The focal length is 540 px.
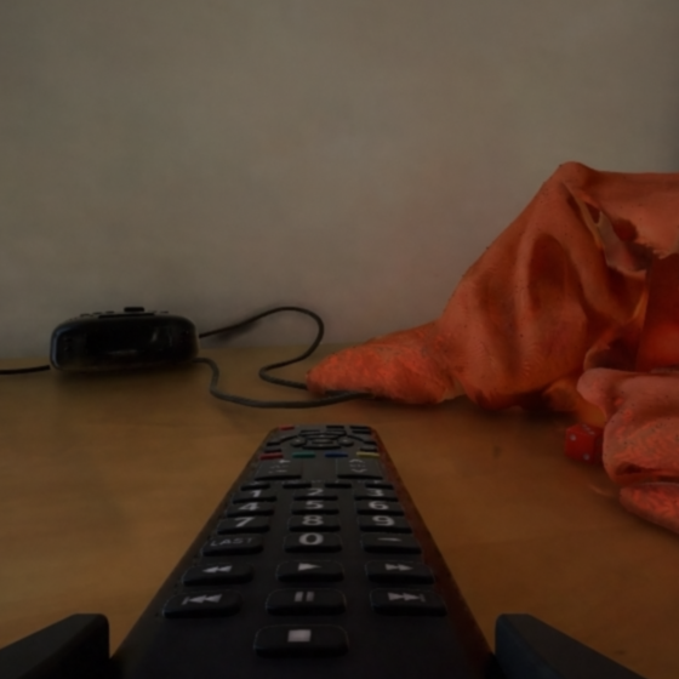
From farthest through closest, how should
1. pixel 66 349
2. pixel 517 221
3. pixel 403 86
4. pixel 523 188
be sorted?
pixel 523 188 > pixel 403 86 > pixel 66 349 > pixel 517 221

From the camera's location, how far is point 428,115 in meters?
0.518

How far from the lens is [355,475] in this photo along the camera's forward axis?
147mm

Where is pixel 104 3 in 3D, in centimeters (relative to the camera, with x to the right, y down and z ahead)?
(-19.2, -27.6, 43.5)

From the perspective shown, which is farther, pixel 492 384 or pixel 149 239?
pixel 149 239

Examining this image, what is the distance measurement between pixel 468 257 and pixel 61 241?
0.389 metres

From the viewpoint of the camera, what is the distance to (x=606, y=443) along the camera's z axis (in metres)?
0.228

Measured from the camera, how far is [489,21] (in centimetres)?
51.3

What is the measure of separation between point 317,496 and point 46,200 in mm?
438

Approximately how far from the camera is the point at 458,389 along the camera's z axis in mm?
349

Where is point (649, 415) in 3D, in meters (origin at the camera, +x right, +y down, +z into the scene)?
(0.133, 0.032, 0.232)

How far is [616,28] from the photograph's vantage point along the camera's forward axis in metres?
0.545

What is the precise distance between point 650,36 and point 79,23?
1.802 ft

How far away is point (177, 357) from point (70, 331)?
0.078 metres

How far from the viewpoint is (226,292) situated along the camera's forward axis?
1.662 feet

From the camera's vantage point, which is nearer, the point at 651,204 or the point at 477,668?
the point at 477,668

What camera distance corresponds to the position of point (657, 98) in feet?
1.879
